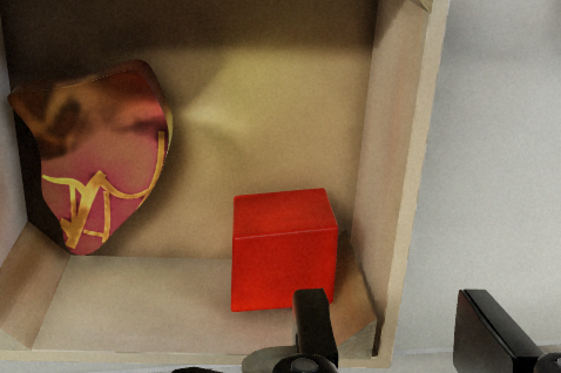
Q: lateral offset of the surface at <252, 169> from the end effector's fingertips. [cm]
left 3 cm
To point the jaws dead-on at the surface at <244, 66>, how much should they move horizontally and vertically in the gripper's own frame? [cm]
left 4 cm, then up 6 cm
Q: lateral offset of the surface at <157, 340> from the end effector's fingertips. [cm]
left 6 cm
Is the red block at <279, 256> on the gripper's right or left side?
left
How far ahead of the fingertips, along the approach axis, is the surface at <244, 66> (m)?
approximately 0.08 m
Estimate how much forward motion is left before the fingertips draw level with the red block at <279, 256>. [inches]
approximately 2 in
